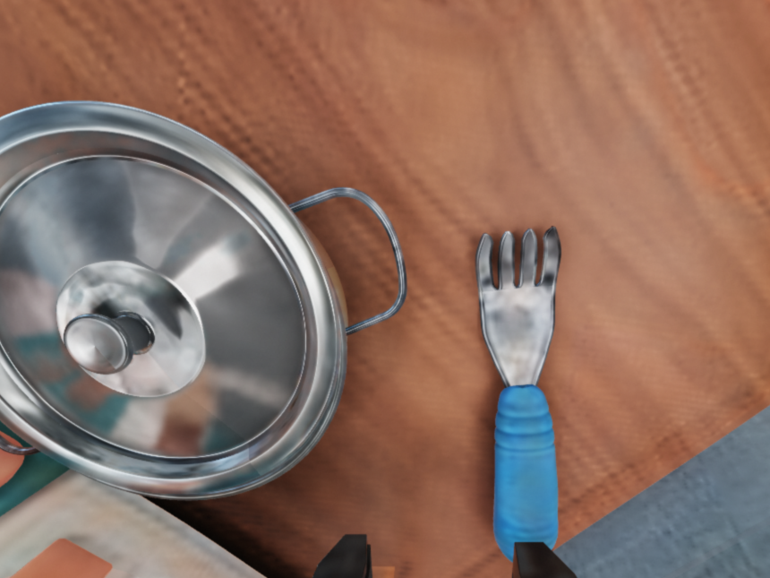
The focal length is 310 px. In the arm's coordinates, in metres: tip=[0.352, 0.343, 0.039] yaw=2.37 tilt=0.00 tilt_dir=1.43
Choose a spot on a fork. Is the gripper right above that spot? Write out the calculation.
Fork: at (517, 312)
Where the gripper would land: (435, 455)
Offset right in the picture ≈ 0.026 m
Offset up in the picture ≈ 0.060 m
Picture right, in the arm's axes = (cos(yaw), sin(yaw)) = (cos(2.37), sin(2.37)) = (-0.717, 0.697)
Picture up, in the arm's axes = (-sin(yaw), cos(yaw)) = (-0.697, -0.717)
Move = offset right × picture right + offset up × picture up = 0.026 × (-0.717, 0.697) + 0.060 × (-0.697, -0.717) = (-0.060, -0.025) m
Target = tip + move = (0.352, 0.343) + (-0.060, -0.025) = (0.292, 0.318) m
Distance to move = √((-0.060)² + (-0.025)²) = 0.065 m
Lined up (within 0.02 m)? 0.065 ≥ 0.02, so no
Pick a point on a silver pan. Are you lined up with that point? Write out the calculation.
Silver pan: at (345, 193)
Where the gripper would land: (435, 455)
Offset right in the picture ≈ -0.024 m
Offset up in the picture ≈ 0.097 m
Picture right, in the arm's axes = (cos(yaw), sin(yaw)) = (cos(2.37), sin(2.37)) = (-0.717, 0.697)
Picture up, in the arm's axes = (-sin(yaw), cos(yaw)) = (-0.697, -0.717)
Move = offset right × picture right + offset up × picture up = -0.024 × (-0.717, 0.697) + 0.097 × (-0.697, -0.717) = (-0.050, -0.086) m
Target = tip + move = (0.352, 0.343) + (-0.050, -0.086) = (0.302, 0.257) m
Distance to move = √((-0.050)² + (-0.086)²) = 0.099 m
Lined up (within 0.02 m)? 0.099 ≥ 0.02, so no
